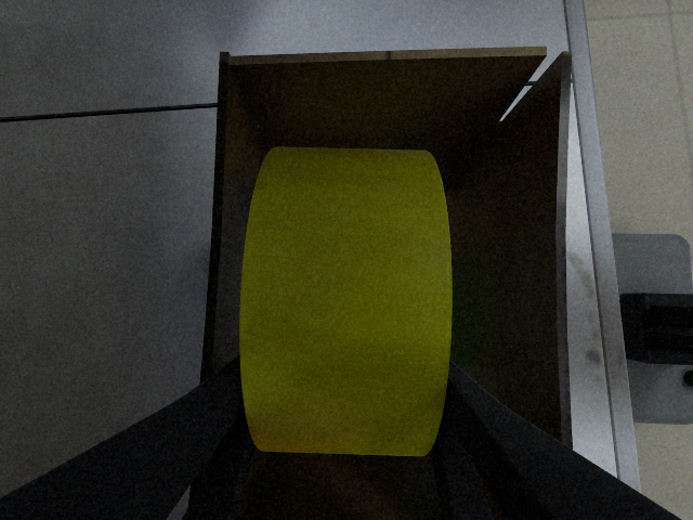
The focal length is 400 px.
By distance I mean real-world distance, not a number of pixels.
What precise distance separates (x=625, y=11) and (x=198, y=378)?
1.66 metres

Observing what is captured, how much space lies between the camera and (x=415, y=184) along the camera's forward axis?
0.10 meters

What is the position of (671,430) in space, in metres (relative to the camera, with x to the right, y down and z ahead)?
(0.926, 0.485, 1.139)

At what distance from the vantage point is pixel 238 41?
0.27m

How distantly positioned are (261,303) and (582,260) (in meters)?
0.22

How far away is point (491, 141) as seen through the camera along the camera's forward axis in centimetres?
14.7

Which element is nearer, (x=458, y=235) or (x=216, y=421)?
(x=216, y=421)

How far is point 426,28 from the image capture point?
0.857 ft

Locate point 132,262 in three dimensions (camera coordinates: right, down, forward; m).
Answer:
(-0.136, 0.002, 0.254)

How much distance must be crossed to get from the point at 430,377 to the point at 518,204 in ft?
0.21

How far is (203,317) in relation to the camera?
24.8cm

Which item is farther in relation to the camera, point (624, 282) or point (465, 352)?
point (624, 282)

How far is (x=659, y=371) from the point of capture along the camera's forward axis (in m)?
0.96

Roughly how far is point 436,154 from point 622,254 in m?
1.05

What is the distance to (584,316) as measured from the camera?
0.24 m

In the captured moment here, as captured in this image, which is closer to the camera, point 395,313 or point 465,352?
point 395,313

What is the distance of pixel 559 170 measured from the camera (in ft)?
0.32

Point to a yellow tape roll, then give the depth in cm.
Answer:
(318,219), 9.1 cm
